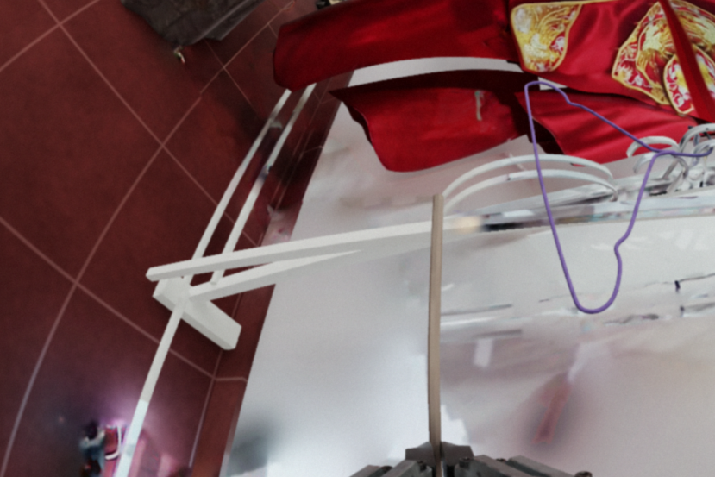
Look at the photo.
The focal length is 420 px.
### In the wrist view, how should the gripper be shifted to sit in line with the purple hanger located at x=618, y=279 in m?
right by 0.190 m, then up by 0.108 m

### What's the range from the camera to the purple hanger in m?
0.364 m

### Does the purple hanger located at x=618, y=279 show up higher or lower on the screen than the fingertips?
higher

